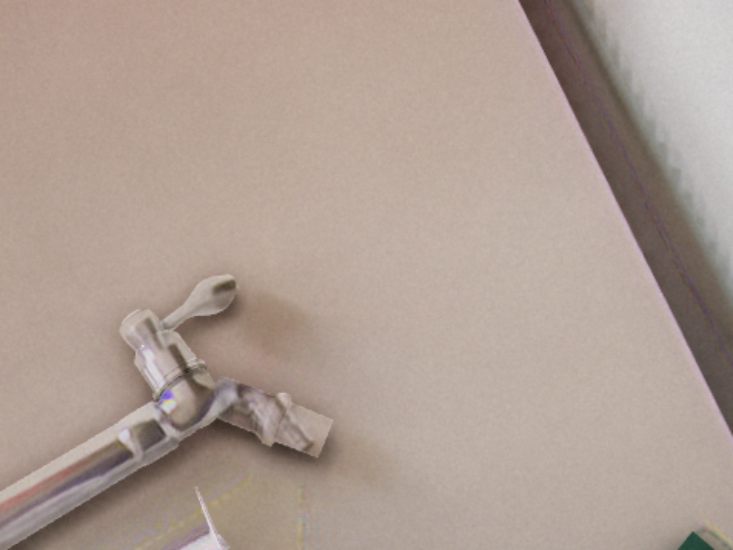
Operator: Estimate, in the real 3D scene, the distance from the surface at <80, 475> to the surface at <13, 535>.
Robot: 1.5 inches
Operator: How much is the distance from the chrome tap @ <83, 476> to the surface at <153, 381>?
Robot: 2.3 inches
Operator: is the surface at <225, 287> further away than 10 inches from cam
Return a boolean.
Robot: True
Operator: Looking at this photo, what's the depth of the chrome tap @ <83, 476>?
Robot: 23.4 inches
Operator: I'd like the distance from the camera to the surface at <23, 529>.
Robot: 23.0 inches
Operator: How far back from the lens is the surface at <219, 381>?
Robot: 24.9 inches
